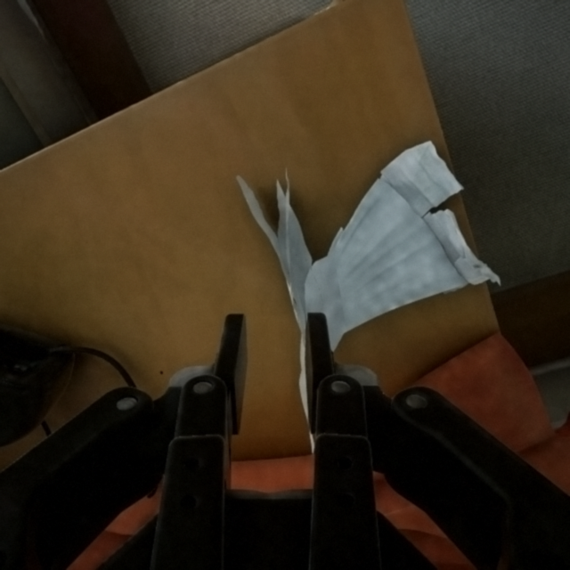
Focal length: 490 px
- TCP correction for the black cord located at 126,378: Left: 3.5 inches, down: 3.2 inches.
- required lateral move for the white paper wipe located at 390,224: Right.
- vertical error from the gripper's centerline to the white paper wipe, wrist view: Up: 0.6 inches.
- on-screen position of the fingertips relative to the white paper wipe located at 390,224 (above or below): Below.
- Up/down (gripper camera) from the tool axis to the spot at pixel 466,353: Down.
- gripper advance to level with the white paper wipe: 2.8 inches.
